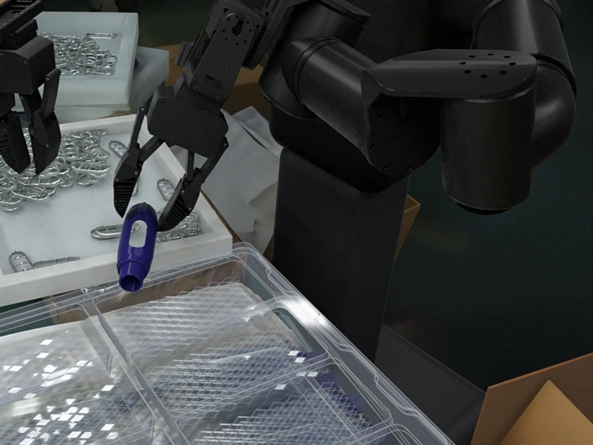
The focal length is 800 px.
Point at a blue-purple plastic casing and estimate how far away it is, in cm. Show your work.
Location: (135, 266)
Edges: (119, 244), (154, 249)
Span in pixels = sqrt((154 - 119)^2 + (249 - 244)^2) = 35 px
Actual span: about 3.7 cm
Distance from the camera = focal length * actual span / span in pixels = 800 * 3.7 / 35 = 84.6 cm
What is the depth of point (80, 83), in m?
1.247
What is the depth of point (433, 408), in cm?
158.6
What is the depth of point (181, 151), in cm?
203.6
